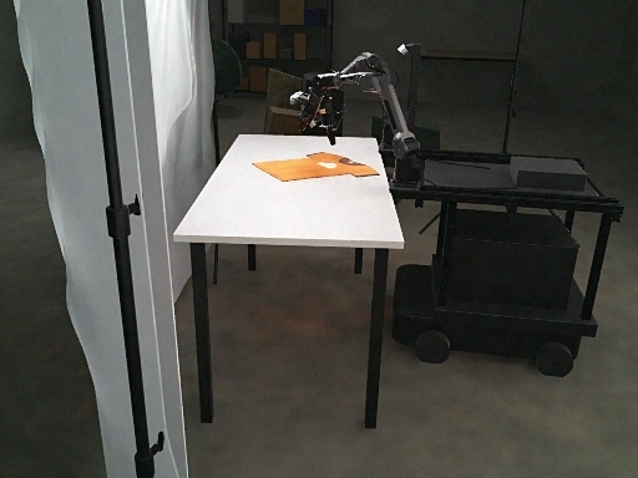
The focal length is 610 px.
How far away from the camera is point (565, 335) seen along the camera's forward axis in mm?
2474

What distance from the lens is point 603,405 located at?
232.6 cm

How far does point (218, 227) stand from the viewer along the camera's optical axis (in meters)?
1.927

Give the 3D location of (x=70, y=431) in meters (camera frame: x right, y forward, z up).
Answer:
(-0.864, 2.122, -0.669)

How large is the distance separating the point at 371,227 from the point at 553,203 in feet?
2.390

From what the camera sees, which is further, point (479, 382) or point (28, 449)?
point (479, 382)

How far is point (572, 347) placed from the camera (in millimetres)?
2500

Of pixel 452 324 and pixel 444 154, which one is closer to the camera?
pixel 452 324

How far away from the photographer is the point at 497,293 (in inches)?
99.91

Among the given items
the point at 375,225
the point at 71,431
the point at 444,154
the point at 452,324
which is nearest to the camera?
the point at 375,225

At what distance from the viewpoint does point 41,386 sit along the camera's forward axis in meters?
2.354

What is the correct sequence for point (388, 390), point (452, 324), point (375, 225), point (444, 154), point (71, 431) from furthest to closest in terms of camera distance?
point (444, 154) > point (452, 324) > point (388, 390) > point (71, 431) > point (375, 225)

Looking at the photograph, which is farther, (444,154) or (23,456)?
(444,154)

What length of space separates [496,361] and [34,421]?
1815 mm

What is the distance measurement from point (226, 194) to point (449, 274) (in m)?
0.984

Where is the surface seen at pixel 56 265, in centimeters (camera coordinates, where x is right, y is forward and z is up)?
(-144.4, 336.3, -14.8)

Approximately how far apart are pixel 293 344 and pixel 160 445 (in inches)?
63.87

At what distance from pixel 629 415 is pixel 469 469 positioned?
73.0 centimetres

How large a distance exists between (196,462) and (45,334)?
3.672 ft

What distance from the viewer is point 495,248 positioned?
2467 mm

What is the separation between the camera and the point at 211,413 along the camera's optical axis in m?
2.162

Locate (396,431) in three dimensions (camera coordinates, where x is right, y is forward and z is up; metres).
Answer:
(0.276, 2.161, -0.681)

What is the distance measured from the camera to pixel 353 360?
8.428 feet
